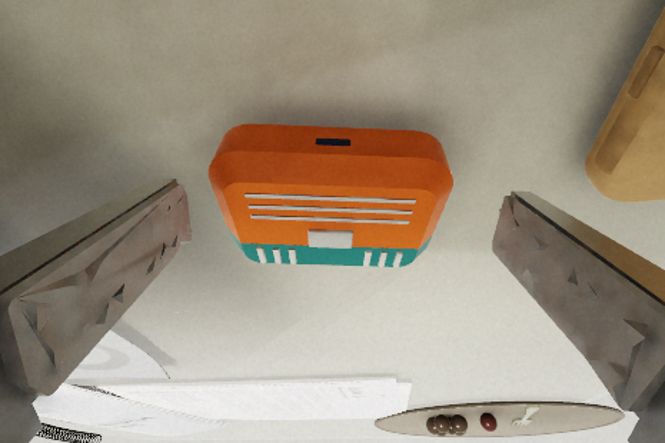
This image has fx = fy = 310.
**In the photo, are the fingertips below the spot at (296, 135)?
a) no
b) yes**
b)

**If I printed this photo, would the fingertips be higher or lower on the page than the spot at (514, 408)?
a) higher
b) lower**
a)

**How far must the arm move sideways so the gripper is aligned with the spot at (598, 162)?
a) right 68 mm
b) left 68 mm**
a)

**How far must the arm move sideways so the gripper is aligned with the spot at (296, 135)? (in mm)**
left 11 mm

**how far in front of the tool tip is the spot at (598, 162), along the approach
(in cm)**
1.4 cm

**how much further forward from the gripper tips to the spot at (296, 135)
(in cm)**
0.8 cm

